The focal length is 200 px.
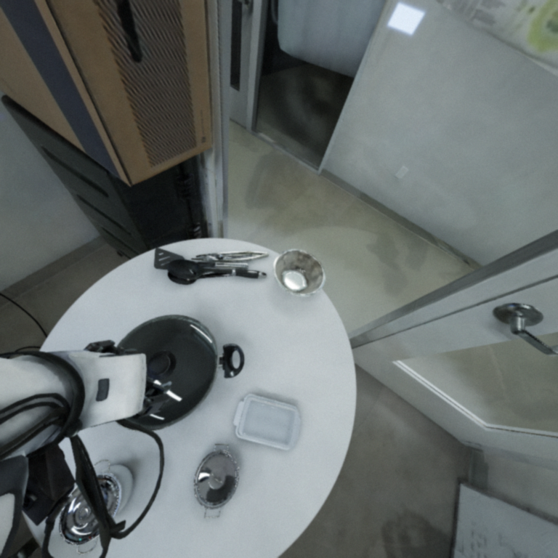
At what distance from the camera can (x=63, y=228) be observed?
1194mm

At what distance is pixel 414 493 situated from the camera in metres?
1.15

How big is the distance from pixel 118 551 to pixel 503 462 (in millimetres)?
1840

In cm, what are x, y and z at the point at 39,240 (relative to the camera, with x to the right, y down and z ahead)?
(-133.3, -21.6, 113.2)

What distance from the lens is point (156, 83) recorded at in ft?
1.67

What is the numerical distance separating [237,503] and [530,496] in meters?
1.53

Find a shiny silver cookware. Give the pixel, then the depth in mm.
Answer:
[224, 480], 464 mm

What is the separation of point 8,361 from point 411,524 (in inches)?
71.09

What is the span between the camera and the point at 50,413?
17.3 cm

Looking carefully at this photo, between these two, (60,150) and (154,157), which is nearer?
(154,157)

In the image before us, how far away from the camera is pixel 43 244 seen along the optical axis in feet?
3.80

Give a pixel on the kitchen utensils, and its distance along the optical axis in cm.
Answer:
(158, 257), 68.2 cm

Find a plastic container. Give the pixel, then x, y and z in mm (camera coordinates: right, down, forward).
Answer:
(282, 421), at (8, 354, 507)

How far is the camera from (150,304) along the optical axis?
0.65 m

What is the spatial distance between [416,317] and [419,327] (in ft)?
0.20

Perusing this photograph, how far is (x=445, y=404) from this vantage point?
3.717ft

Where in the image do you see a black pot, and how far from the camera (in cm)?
[229,368], 51.5 cm

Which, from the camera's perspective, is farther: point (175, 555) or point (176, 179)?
point (176, 179)

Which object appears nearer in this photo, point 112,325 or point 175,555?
point 175,555

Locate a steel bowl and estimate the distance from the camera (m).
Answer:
[293, 276], 0.813 m

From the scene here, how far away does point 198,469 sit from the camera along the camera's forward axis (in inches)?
18.27

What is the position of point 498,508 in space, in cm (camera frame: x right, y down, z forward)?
(111.8, 117.0, 103.7)
